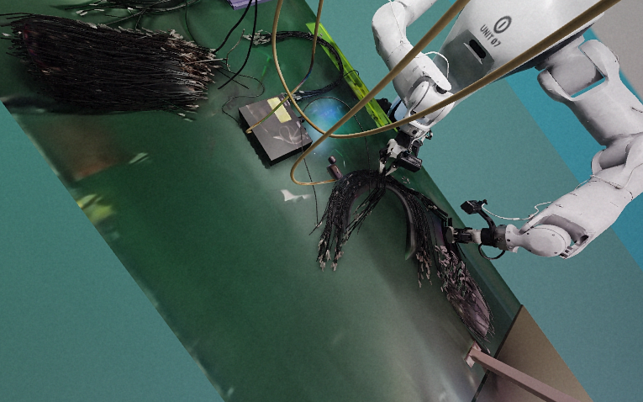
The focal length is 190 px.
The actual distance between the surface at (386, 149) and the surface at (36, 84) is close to 1128 millimetres.
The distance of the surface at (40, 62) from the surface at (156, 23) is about 404 millimetres.
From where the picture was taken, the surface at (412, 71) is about 530 millimetres away.
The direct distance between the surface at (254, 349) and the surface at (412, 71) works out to 982 millimetres.
